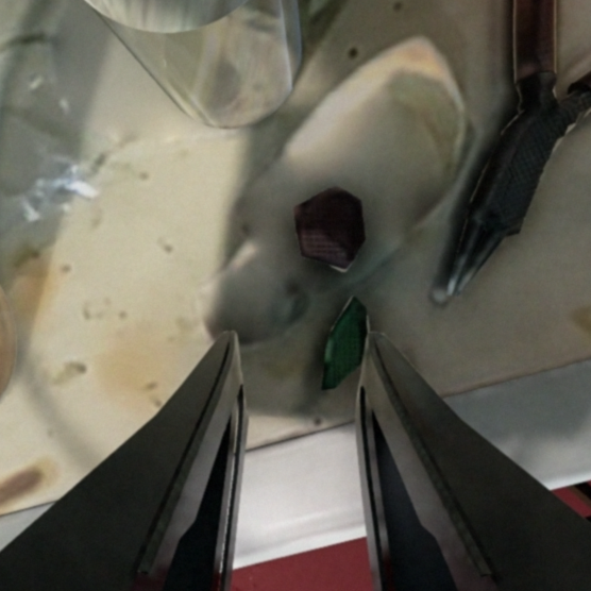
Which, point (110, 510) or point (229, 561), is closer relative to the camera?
point (110, 510)

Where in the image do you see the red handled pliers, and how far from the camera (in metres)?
(521, 174), 0.109 metres

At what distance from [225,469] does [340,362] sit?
4.2cm

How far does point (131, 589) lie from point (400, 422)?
0.137 feet

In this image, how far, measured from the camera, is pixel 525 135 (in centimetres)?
10.8

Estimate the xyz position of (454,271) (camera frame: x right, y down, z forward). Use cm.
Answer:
(4.2, -0.6, 11.4)

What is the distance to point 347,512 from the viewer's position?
12.3cm

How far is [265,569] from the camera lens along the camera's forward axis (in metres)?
1.07

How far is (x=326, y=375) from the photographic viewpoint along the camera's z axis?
0.12 metres

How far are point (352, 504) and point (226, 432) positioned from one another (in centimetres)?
5.6

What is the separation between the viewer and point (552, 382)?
0.385 ft

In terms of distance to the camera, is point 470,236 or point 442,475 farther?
point 470,236

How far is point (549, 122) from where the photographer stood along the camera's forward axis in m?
0.11

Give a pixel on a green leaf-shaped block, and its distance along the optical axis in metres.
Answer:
[355,313], 0.113 metres

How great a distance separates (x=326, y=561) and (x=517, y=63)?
1.20m

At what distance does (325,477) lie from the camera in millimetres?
123

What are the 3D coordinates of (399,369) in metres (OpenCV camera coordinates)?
(0.020, 0.014, 0.081)

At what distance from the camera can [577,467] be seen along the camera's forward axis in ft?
0.39

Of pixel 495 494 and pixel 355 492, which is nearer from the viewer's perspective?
pixel 495 494
